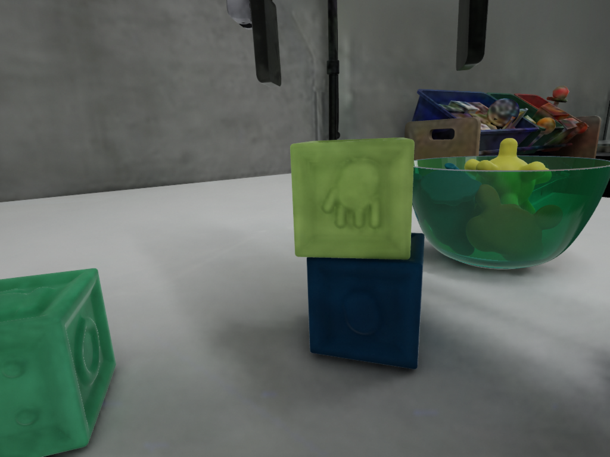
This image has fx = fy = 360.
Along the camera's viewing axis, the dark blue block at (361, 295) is 17 cm out.
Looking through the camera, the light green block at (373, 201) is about 16 cm away.
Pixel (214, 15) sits 92 cm from the camera.
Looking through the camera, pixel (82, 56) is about 79 cm away.
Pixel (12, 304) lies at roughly 13 cm from the camera.
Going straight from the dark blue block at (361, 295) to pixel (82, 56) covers 90 cm.
